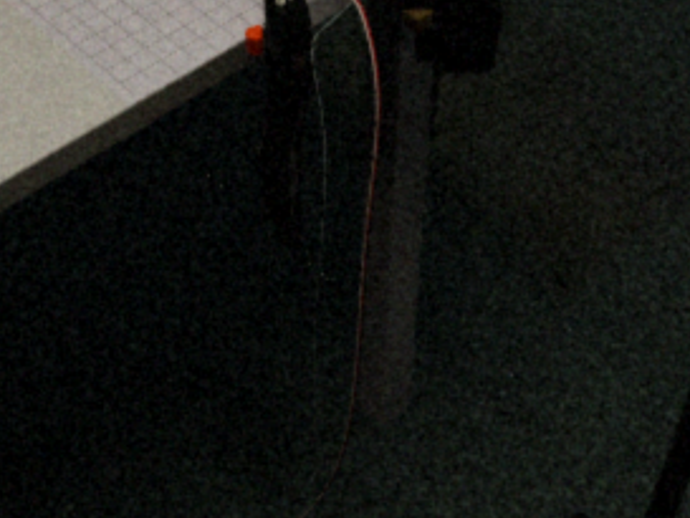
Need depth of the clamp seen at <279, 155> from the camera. 91 centimeters
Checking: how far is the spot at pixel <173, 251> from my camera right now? 176 centimeters
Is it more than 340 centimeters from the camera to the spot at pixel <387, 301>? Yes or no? no
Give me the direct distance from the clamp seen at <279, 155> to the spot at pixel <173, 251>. 87 centimeters
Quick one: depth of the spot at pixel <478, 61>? 105 centimeters
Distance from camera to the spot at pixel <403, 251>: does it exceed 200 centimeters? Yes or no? no
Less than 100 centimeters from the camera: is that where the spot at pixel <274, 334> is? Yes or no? no
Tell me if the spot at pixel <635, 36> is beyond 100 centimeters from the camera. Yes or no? yes
